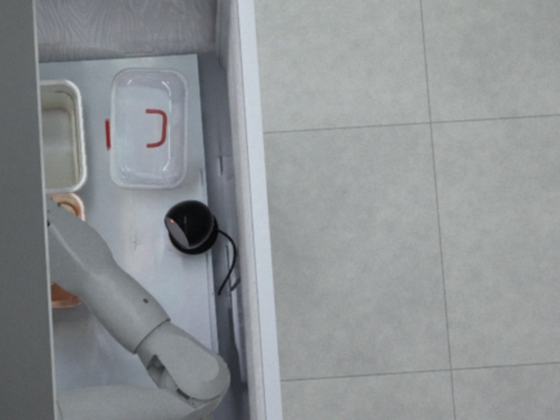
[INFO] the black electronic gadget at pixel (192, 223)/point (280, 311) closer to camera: The black electronic gadget at pixel (192, 223).
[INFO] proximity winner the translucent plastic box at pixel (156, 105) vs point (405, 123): The translucent plastic box at pixel (156, 105).
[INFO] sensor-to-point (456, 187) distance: 5.33 meters.
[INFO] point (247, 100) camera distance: 3.37 meters.
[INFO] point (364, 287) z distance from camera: 5.28 meters.
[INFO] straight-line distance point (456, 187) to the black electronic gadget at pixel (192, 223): 1.12 meters.
